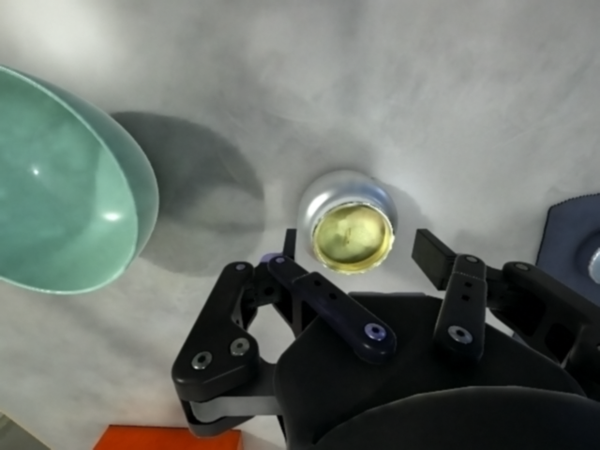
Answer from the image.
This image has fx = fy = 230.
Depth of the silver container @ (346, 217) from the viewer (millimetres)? The silver container @ (346, 217) sits about 177 mm away.
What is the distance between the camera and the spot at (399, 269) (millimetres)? Roughly 249 mm.
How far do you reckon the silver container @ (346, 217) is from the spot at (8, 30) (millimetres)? Best guess: 289 mm.
